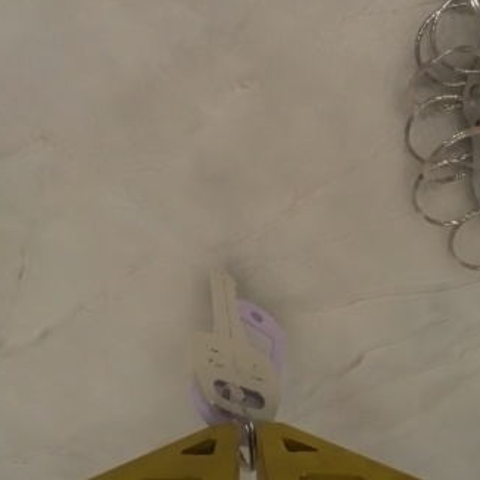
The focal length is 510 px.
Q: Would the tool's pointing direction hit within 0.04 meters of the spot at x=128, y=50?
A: no
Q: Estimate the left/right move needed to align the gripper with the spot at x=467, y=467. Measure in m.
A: 0.086 meters right or so.
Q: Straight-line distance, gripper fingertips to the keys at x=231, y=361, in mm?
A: 23 millimeters from the fingertips.
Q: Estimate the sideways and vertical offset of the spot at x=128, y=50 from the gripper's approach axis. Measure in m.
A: Go 0.035 meters left and 0.069 meters up.
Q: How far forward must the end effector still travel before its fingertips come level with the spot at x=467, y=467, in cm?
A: Something like 7.3 centimeters.
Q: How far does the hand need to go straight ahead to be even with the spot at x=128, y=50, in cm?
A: Approximately 7.7 centimeters.
